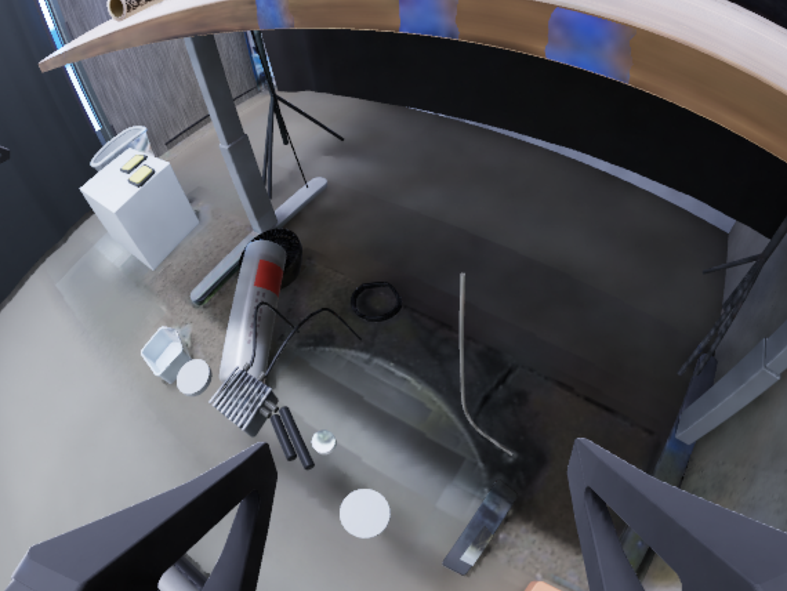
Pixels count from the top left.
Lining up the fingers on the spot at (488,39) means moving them 2.6 cm right and 13.2 cm up.
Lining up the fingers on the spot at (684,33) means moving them 9.5 cm right and 13.9 cm up.
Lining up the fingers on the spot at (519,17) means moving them 3.6 cm right and 13.9 cm up.
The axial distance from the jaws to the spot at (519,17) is 7.0 cm.
